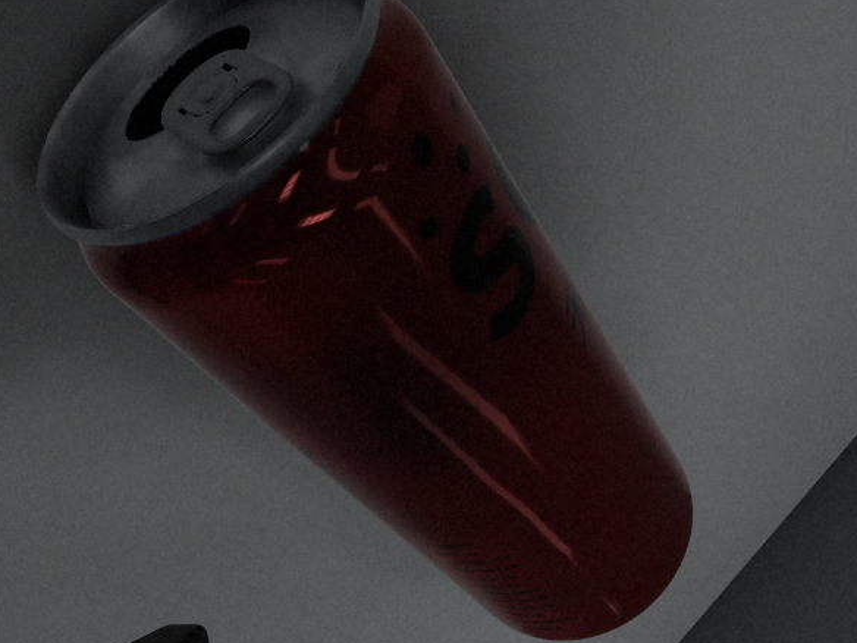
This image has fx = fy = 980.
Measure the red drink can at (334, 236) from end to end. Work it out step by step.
Physical size ≈ 14.5 cm
Edge pixels: (141, 16), (653, 601)
Size in pixels = √((653 − 141)² + (601 − 16)²) = 777 px
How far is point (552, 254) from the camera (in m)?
0.162
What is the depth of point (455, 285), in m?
0.136
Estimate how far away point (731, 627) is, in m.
0.355
